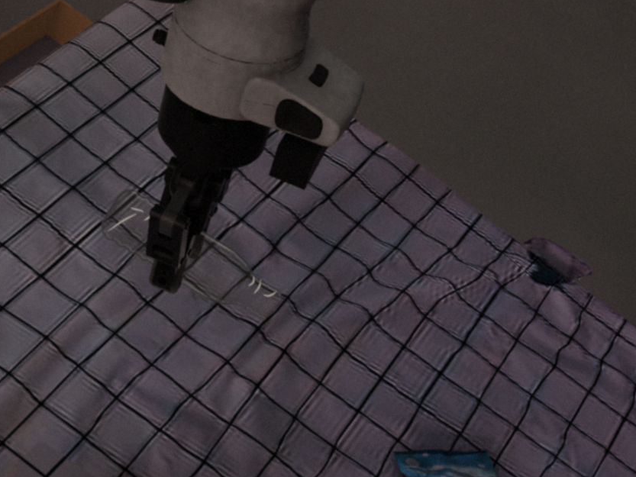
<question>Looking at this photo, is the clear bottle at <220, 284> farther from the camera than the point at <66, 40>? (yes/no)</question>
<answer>No.</answer>
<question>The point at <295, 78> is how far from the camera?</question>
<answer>100.1cm.</answer>
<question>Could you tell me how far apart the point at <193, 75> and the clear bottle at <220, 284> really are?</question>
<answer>18.6cm.</answer>
